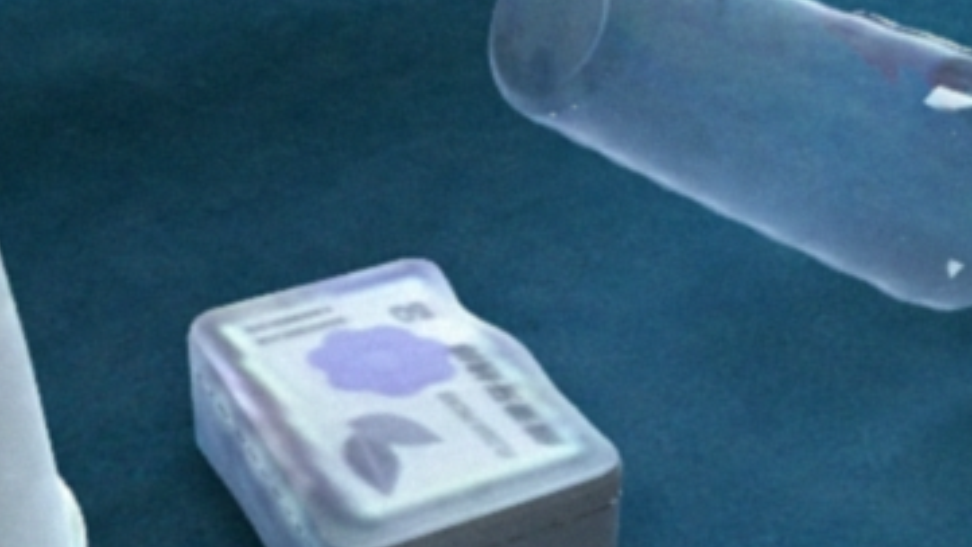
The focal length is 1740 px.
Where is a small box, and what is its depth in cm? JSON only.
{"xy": [453, 467], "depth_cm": 31.0}
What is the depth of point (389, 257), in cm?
43.8
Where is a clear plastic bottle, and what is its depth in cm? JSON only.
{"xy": [941, 181], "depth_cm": 36.7}
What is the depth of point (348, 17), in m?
0.57
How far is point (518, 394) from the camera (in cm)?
32.9
